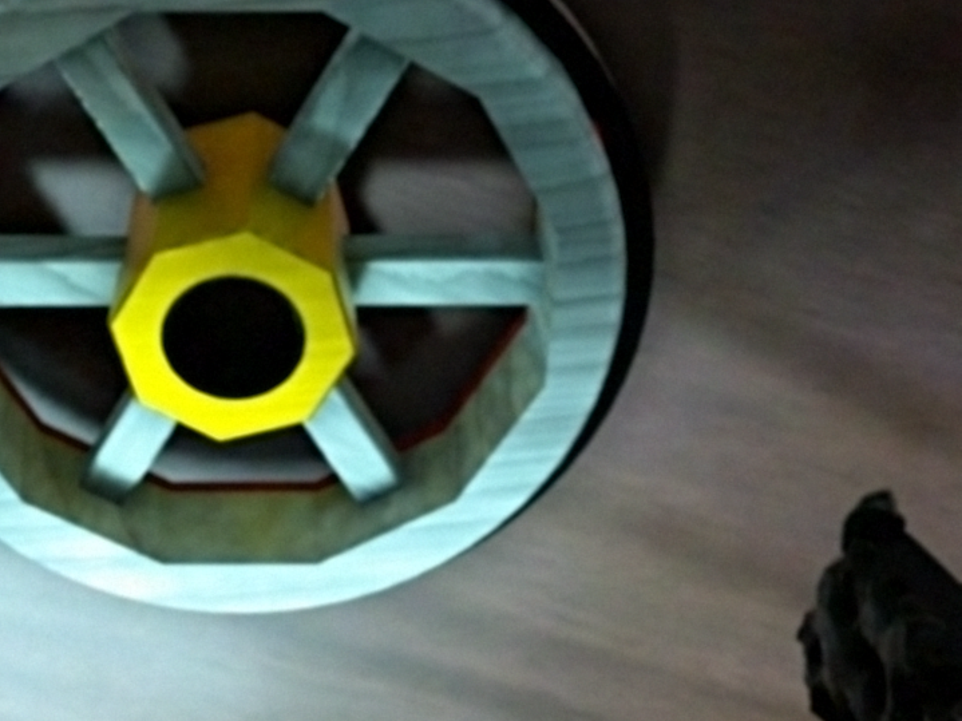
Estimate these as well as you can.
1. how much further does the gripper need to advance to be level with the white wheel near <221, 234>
about 0.9 inches
